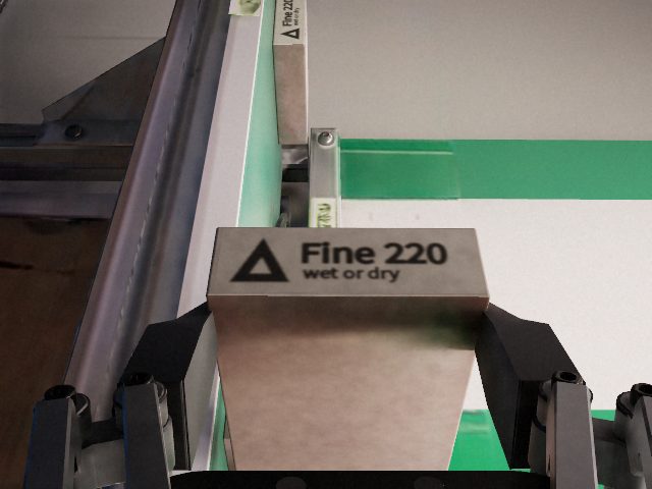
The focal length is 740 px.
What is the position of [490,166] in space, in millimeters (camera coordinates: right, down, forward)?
(151, -71, 674)

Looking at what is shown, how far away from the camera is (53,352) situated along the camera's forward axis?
566mm

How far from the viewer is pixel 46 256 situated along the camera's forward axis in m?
0.636

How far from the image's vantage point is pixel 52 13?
100.3 cm

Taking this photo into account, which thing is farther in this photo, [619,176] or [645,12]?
[645,12]

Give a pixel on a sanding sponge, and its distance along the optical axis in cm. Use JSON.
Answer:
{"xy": [390, 334], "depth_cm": 18.2}

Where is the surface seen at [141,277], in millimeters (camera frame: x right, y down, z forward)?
(-77, 14, 308)

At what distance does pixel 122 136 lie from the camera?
67.5 cm

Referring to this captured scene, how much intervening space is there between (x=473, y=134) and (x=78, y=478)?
739 millimetres

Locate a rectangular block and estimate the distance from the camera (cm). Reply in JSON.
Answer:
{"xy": [287, 94], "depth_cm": 57.3}

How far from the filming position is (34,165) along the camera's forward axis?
0.684m

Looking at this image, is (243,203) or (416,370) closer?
(416,370)

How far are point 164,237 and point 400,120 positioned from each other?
556 millimetres

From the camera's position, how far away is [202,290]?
0.285 m

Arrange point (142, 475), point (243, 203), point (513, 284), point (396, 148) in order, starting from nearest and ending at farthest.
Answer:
point (142, 475) → point (243, 203) → point (513, 284) → point (396, 148)

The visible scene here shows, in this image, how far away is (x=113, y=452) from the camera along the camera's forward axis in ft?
0.429

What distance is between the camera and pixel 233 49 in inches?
16.31

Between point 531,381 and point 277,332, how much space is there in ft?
0.218

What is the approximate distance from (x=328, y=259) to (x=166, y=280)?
14.0 cm
